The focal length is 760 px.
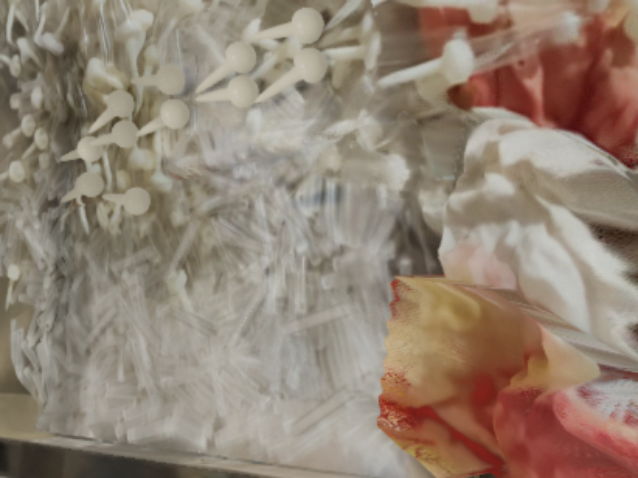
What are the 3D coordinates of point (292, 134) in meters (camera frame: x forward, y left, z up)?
(0.360, 0.013, 0.050)

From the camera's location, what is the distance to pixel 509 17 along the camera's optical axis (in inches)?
11.13

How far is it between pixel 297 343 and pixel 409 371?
0.095 meters

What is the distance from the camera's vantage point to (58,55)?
0.522m

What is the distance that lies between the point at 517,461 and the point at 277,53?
22.6 centimetres

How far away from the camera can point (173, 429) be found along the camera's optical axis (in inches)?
17.07

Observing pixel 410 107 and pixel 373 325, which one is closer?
pixel 410 107

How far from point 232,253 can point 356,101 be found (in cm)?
11.4

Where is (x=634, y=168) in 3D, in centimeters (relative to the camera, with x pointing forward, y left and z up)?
(25.9, -10.8, 2.4)

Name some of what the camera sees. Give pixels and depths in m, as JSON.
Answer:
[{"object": "red cloth", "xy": [567, 10], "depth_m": 0.269}]

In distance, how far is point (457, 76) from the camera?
29.6 cm

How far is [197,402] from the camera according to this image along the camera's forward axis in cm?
41.8

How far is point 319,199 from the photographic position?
357 mm

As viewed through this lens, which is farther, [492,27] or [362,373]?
[362,373]

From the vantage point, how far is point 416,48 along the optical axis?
308mm

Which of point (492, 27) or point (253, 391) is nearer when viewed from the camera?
point (492, 27)

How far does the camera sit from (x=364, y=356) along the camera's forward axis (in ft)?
1.122

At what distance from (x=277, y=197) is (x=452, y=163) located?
10.0 centimetres
